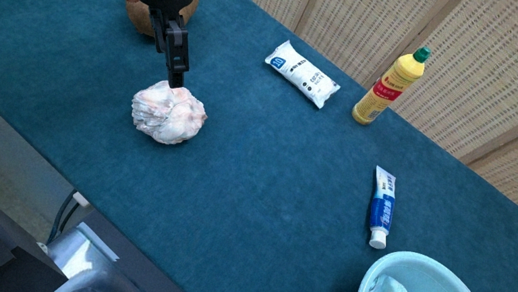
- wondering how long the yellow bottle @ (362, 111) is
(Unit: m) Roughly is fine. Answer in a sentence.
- Based on the photo, the length of the yellow bottle @ (362, 111) is estimated at 0.20 meters.
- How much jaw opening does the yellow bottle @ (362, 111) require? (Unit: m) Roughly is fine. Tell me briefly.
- Measured across, the yellow bottle @ (362, 111) comes to 0.06 meters.
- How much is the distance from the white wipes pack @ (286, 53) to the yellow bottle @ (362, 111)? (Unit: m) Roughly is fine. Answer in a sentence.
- Taking depth into account, the white wipes pack @ (286, 53) and the yellow bottle @ (362, 111) are 0.25 meters apart.
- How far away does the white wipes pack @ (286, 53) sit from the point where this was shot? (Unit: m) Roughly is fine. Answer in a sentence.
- The distance from the camera to the white wipes pack @ (286, 53) is 0.76 meters.
